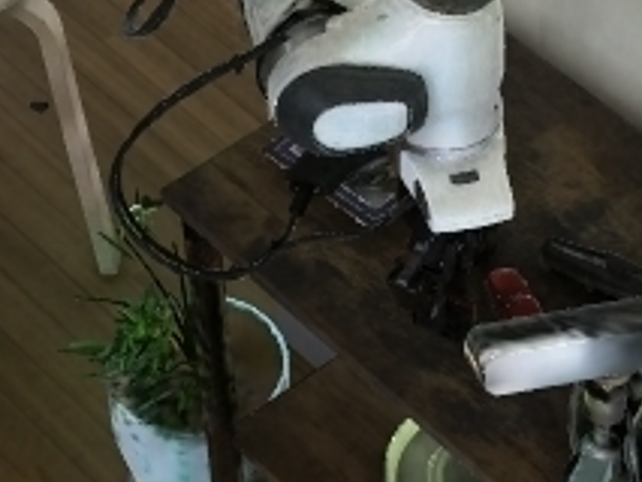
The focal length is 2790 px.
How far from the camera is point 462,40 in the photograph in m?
2.02

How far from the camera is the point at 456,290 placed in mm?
2284

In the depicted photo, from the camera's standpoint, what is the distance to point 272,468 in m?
2.66

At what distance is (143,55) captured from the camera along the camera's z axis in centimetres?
366.8

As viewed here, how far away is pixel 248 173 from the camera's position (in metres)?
2.46

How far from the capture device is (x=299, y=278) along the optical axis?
2.38 meters

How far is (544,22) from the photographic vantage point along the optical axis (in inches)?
99.81

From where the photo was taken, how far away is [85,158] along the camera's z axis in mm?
3245
